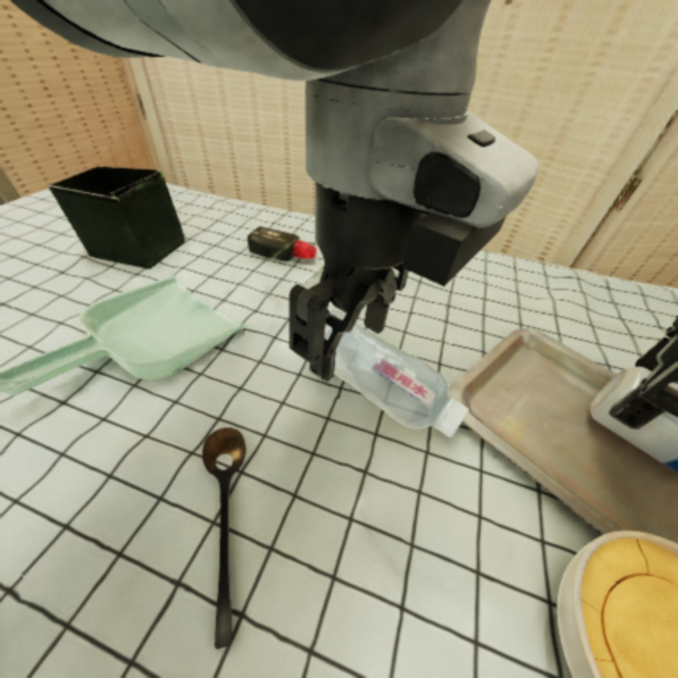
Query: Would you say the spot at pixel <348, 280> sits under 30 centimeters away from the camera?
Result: yes
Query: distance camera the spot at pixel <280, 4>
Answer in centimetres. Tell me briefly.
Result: 7 centimeters.
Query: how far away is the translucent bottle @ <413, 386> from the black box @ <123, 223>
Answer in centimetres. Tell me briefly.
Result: 41 centimeters
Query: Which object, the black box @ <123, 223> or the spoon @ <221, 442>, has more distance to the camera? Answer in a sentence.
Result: The black box is more distant.
